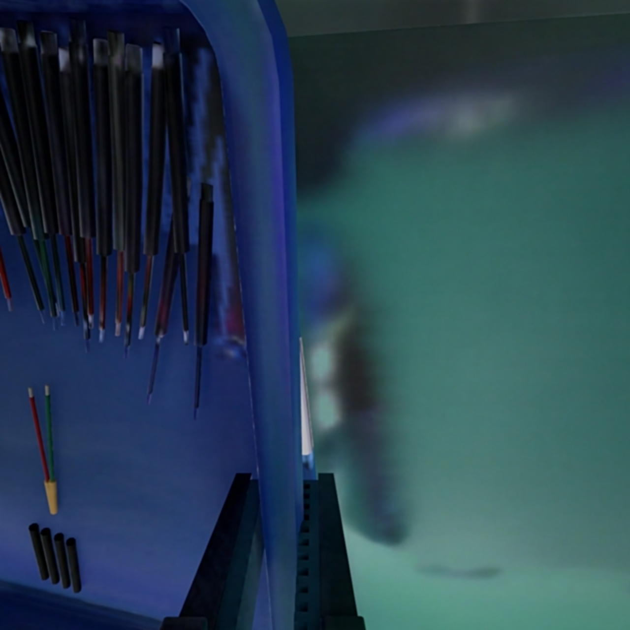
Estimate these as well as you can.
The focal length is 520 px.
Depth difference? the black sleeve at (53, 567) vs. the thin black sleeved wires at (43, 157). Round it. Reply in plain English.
Close to 9 cm.
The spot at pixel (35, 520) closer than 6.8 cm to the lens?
No.
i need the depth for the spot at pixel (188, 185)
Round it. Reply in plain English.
Approximately 9 cm.
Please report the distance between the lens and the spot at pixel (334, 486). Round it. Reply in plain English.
Estimated at 11 cm.
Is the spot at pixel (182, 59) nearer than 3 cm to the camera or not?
No.
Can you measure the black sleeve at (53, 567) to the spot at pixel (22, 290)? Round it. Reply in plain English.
It comes to 11 cm.
